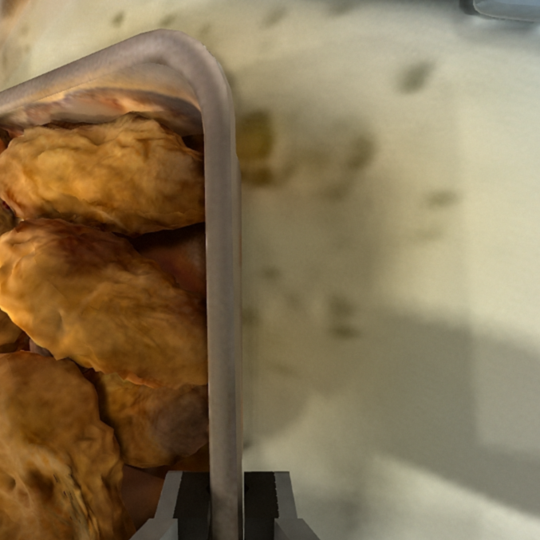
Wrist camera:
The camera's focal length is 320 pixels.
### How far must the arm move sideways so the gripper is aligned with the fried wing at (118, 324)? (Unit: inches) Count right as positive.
-1.4

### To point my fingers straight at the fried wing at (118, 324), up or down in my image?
up

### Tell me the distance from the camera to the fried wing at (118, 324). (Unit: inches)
4.2

